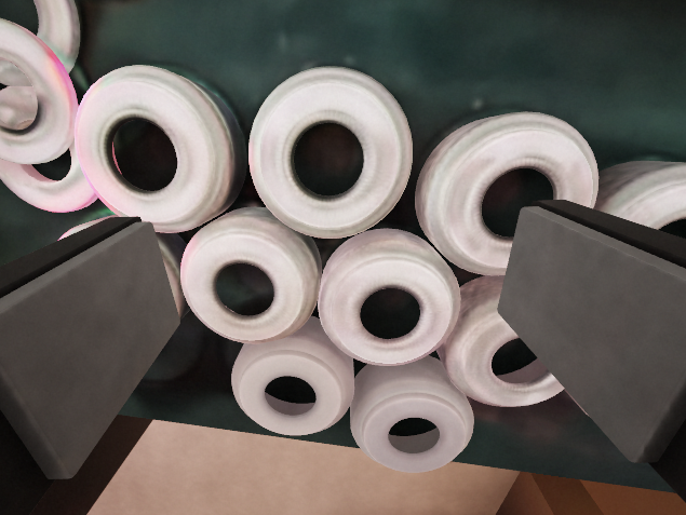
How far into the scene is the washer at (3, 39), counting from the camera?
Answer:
115 millimetres.
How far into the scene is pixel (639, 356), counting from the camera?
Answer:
43 millimetres.
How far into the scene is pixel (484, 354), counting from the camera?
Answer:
149 millimetres.
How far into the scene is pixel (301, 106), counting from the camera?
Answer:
111 millimetres.
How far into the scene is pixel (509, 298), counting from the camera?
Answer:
72 millimetres.
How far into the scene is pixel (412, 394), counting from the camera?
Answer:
161 millimetres.
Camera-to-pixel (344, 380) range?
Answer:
161 millimetres.
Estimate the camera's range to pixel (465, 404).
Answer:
167 millimetres.
